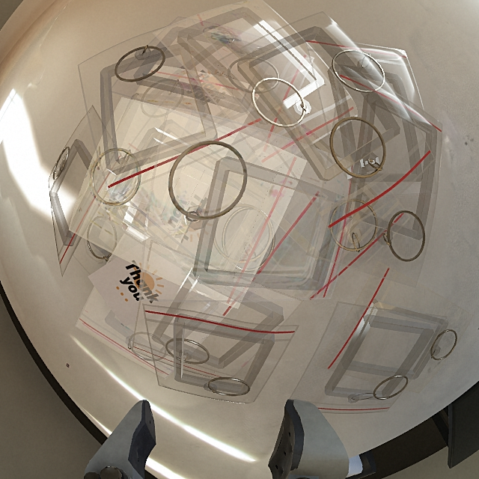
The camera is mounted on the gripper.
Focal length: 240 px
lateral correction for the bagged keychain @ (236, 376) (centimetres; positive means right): 1.1
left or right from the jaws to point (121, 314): left
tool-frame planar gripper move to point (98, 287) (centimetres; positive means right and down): -6.6, -5.0
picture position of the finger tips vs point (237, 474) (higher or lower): higher
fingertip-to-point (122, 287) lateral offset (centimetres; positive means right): -5.0
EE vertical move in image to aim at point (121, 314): up
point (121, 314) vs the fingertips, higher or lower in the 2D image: higher
